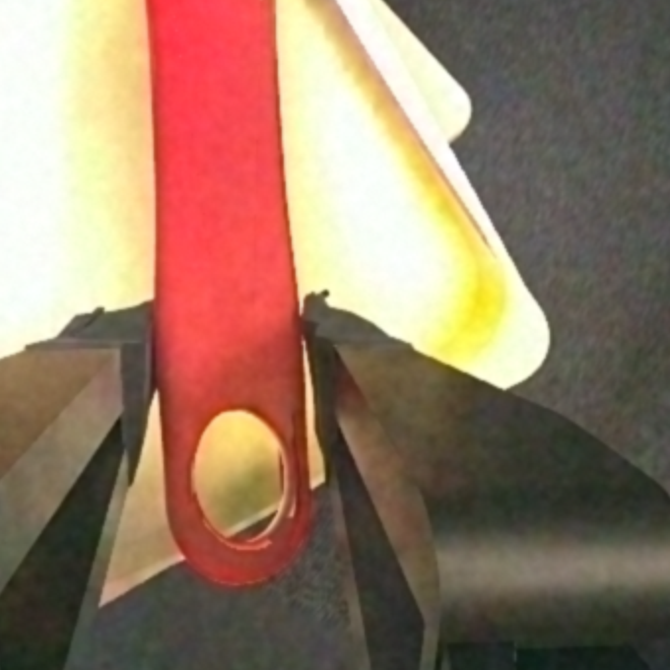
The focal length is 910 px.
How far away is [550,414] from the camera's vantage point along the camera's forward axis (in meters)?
0.09

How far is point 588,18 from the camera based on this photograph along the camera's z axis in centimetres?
29.9

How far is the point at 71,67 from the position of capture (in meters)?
0.19

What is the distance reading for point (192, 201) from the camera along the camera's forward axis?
0.14 meters

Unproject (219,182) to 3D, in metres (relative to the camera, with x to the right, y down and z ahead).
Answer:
(-0.018, -0.024, 0.139)

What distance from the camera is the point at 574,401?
11.88 inches

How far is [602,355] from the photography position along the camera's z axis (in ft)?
0.99

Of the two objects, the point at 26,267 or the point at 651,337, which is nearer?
the point at 26,267

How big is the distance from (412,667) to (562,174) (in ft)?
0.74

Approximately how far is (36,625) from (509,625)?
0.06 m

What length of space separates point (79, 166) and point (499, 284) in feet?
0.30

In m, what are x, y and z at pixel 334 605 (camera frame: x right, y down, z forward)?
(-0.001, 0.085, 0.303)

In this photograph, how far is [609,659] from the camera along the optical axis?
0.07 meters

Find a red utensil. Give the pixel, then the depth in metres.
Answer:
[233,48], 0.144 metres

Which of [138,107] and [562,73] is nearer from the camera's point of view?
[138,107]

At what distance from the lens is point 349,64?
0.621 feet

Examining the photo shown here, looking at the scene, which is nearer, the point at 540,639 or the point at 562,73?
the point at 540,639

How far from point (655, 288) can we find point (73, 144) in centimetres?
19.7
